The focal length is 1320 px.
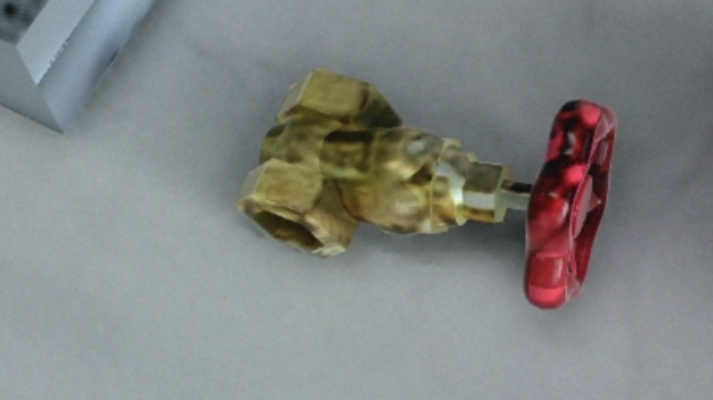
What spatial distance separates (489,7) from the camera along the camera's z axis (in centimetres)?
32.8

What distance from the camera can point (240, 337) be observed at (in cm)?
29.3

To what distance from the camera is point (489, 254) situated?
0.299 m

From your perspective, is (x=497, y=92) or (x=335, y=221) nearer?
(x=335, y=221)

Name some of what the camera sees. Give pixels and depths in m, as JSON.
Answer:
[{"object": "brass valve", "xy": [375, 169], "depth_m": 0.280}]

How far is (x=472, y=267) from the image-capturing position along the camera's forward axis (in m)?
0.298

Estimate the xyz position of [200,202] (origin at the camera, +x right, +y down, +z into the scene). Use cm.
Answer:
(-3.7, 0.1, 30.8)

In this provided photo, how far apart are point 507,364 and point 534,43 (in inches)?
3.24

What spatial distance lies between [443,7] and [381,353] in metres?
0.092

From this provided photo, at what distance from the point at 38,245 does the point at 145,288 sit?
1.12 inches

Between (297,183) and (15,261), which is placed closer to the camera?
(297,183)

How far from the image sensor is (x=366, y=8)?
0.330 meters

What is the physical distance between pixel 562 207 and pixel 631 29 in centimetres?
8.5

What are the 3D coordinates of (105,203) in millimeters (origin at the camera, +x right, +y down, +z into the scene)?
(-59, 1, 309)

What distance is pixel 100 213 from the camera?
1.011 ft

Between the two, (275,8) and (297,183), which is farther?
(275,8)

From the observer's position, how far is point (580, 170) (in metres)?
0.259

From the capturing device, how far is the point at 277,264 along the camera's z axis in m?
0.300
